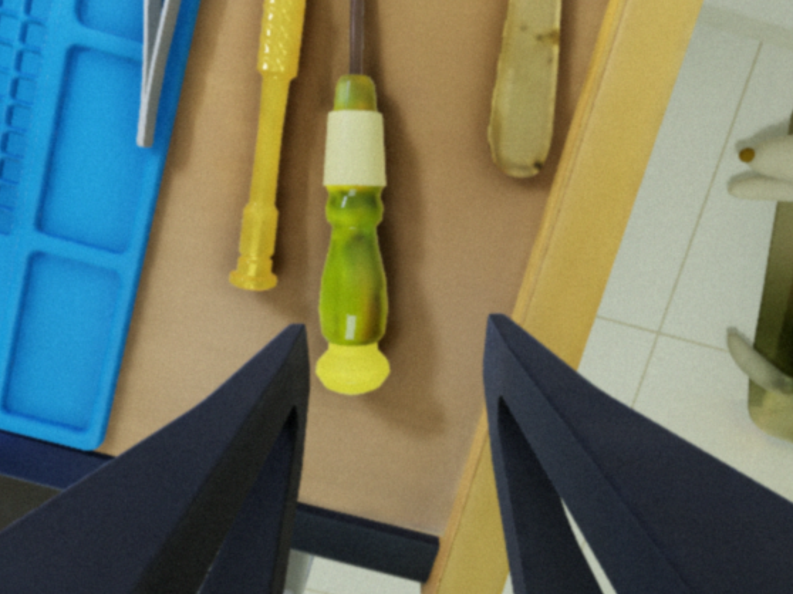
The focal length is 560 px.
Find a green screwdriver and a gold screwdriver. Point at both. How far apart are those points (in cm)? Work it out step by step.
Green screwdriver: at (350, 139), depth ≈ 14.6 cm
Gold screwdriver: at (283, 56), depth ≈ 14.7 cm
Gap across the image ≈ 2.8 cm
Depth gap = 14.7 − 14.6 = 0.1 cm
Total distance = √(gap across the image² + depth gap²) = √(2.8² + 0.1²) = 2.8 cm
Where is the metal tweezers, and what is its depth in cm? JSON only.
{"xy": [161, 39], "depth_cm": 14.7}
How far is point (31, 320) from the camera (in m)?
0.167
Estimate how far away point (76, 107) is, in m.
0.158
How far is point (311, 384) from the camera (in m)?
0.172
